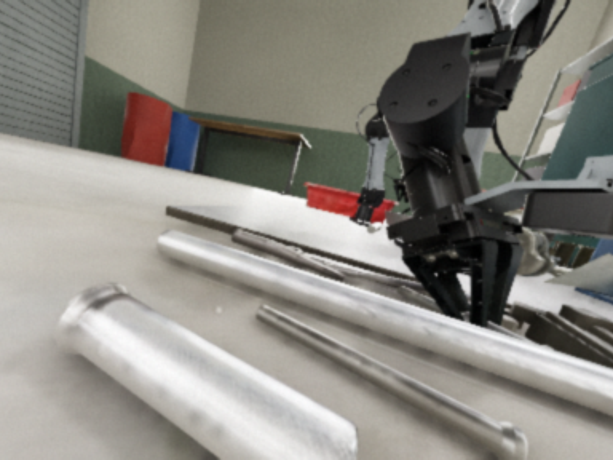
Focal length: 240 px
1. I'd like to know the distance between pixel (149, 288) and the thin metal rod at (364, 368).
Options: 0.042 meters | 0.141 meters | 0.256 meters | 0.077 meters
0.141 meters
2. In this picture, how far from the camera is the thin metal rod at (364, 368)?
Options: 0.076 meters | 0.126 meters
0.126 meters
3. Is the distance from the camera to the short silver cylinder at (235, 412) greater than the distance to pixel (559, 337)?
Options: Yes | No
No
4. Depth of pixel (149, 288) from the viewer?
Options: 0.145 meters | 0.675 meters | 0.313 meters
0.145 meters
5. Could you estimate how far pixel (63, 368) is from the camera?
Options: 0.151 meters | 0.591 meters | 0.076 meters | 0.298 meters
0.076 meters
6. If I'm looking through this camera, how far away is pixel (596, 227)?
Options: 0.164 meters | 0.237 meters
0.164 meters
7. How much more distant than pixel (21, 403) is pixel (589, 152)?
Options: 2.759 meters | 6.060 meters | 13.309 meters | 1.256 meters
1.256 meters
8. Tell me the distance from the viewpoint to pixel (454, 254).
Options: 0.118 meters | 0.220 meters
0.220 meters
